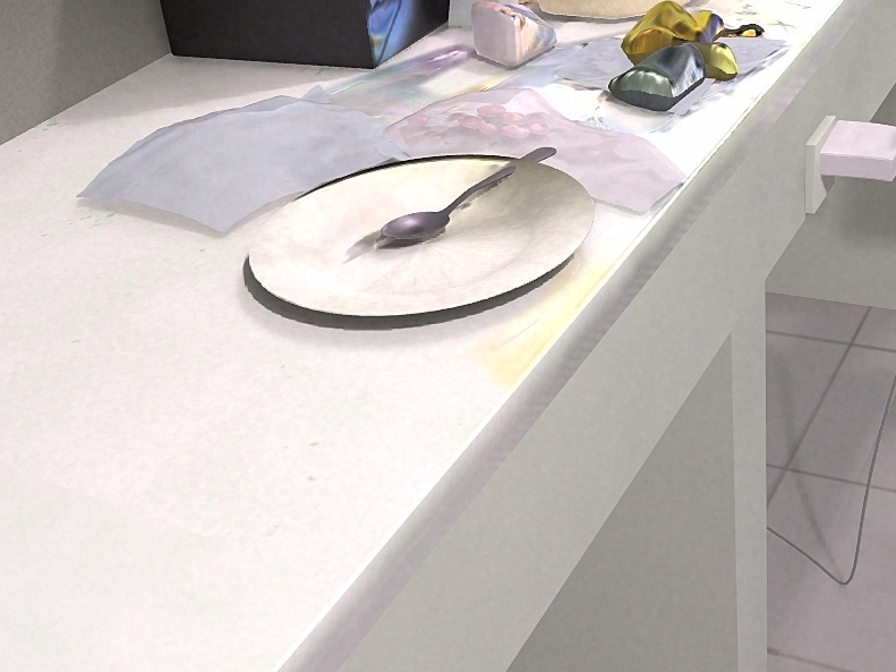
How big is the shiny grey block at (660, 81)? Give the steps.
True size ~ 8.6 cm
Endpoints: (626, 103), (702, 56)
Size in pixels = sqrt((702 - 626)**2 + (103 - 56)**2) = 89 px
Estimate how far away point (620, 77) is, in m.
1.218
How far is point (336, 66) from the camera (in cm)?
141.6
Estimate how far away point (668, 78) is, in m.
1.184
